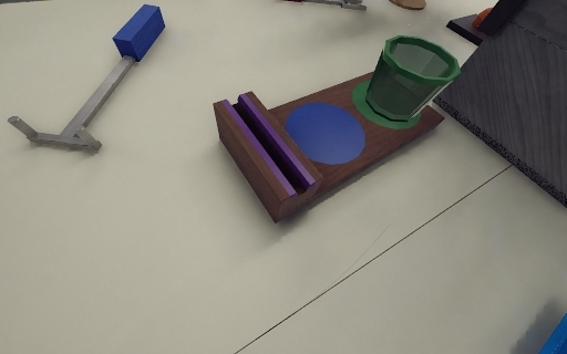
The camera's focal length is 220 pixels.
camera range to the brown wooden stand at (292, 143): 5.4 in
distance from camera to the spot at pixel (524, 11): 6.3 in
dist the brown wooden stand at (292, 143) to the spot at pixel (524, 11): 7.8 in
the spot at pixel (492, 27) range from camera: 6.9 in
the spot at pixel (217, 336) distance from lens: 4.4 in
the spot at pixel (271, 124) camera depth: 5.7 in
